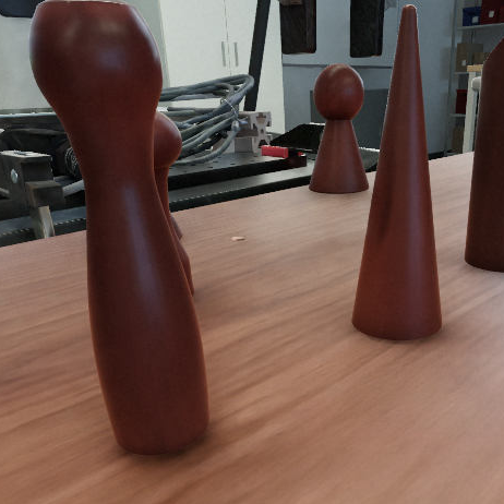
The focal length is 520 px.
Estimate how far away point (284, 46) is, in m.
0.287
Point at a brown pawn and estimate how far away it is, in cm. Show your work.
Pixel: (330, 169)
Opposite edges: (338, 63), (338, 193)
Size in the image = 193 - 63 = 130 px
True size ~ 7.4 cm
Distance = focal length * true size / size in the image = 520 * 7.4 / 130 = 29.6 cm
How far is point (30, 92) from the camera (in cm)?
53.3
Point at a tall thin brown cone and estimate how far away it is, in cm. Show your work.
Pixel: (405, 259)
Opposite edges: (396, 42), (396, 340)
Size in the image = 340 - 42 = 298 px
True size ~ 6.9 cm
Distance = focal length * true size / size in the image = 520 * 6.9 / 298 = 12.0 cm
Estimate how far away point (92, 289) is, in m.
0.082
